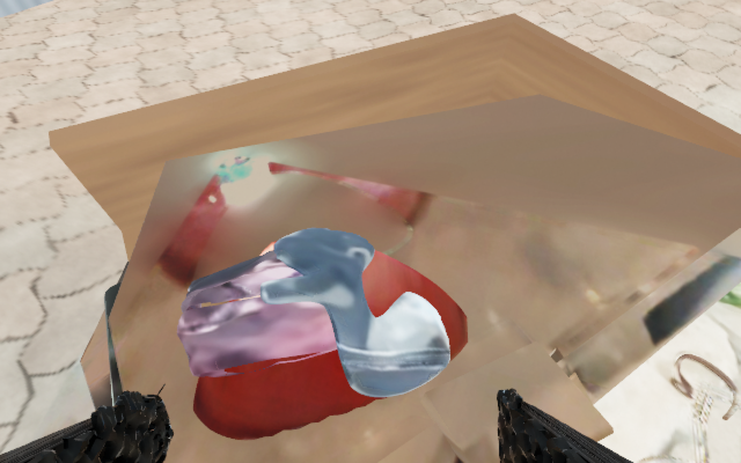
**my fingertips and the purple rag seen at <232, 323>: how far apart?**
14.8 cm

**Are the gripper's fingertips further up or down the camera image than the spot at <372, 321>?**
down

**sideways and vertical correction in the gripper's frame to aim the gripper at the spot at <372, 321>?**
1.1 cm right / 4.5 cm down

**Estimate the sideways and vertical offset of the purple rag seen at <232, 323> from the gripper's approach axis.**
7.3 cm left / 4.1 cm down

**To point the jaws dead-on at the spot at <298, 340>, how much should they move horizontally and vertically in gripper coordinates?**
3.4 cm left / 5.3 cm down

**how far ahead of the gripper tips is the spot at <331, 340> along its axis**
12.9 cm

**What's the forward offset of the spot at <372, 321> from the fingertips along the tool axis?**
13.3 cm

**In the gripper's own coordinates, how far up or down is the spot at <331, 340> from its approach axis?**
5.7 cm down

